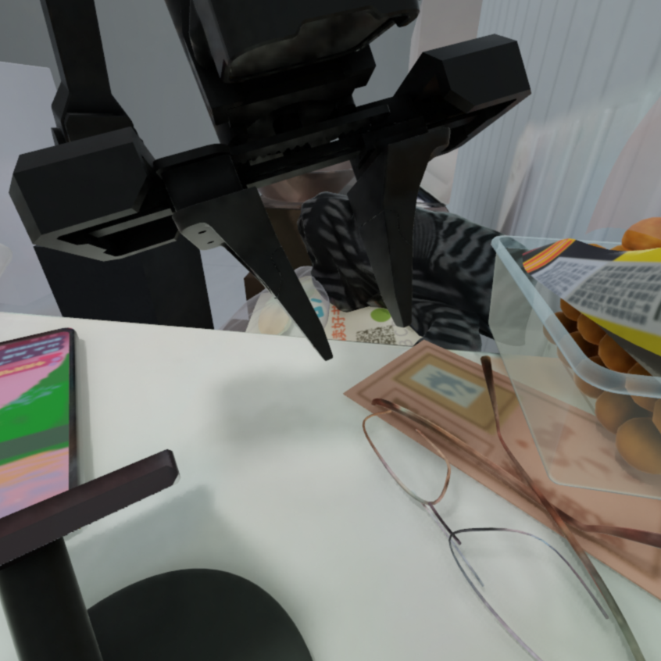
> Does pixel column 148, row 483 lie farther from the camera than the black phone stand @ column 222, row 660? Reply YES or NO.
NO.
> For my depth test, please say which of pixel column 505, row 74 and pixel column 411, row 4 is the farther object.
Between pixel column 505, row 74 and pixel column 411, row 4, the greater distance from the camera belongs to pixel column 505, row 74.
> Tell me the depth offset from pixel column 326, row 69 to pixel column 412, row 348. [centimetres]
Measured from the camera, pixel column 412, row 348 sits behind pixel column 326, row 69 by 13.5cm.
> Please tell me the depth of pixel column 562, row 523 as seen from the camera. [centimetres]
Looking through the camera, pixel column 562, row 523 is about 14.0cm away.
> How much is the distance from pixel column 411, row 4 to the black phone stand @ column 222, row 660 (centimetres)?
The distance separating pixel column 411, row 4 and the black phone stand @ column 222, row 660 is roughly 17.8cm.
